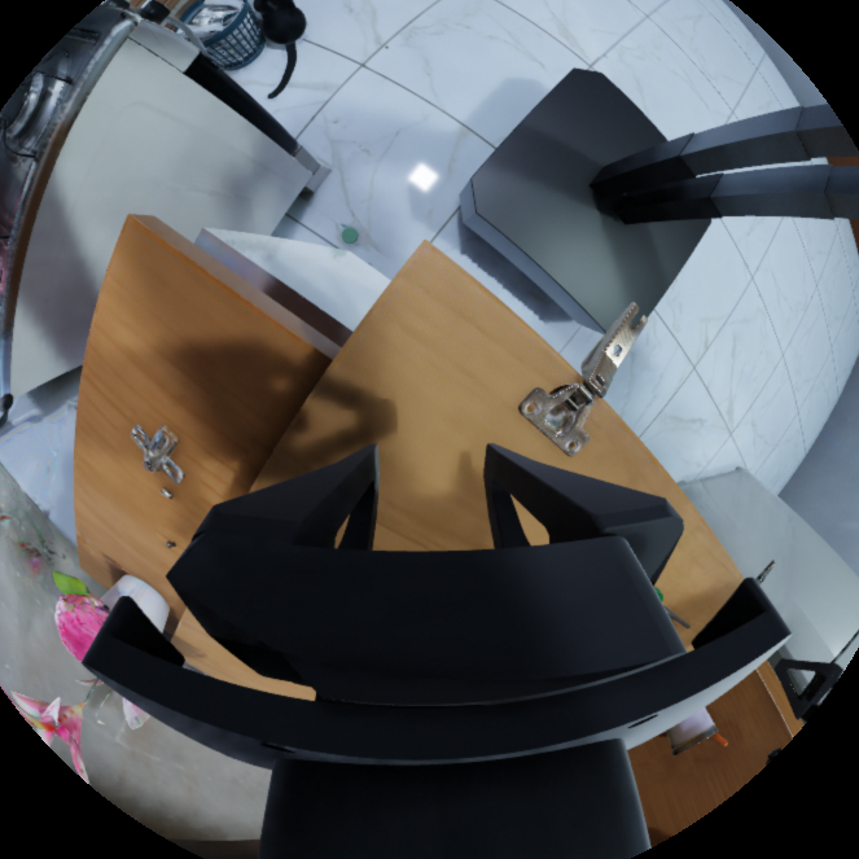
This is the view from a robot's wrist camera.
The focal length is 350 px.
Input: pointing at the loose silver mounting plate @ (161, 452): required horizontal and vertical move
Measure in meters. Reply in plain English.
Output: Adjust 0.167 m to the left and 0.031 m down.
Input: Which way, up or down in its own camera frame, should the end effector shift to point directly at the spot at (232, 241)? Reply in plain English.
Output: Up, in the camera frame.
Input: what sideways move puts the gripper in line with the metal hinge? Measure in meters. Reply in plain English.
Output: 0.073 m to the right, approximately.
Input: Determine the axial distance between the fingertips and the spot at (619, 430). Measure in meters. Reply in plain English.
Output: 0.036 m in the pointing direction.
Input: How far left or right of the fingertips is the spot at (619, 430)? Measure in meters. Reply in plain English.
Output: 0.102 m to the right, more or less.
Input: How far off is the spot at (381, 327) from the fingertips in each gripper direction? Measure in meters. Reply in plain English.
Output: I'd say 0.020 m to the left, 0.040 m up and 0.038 m forward.
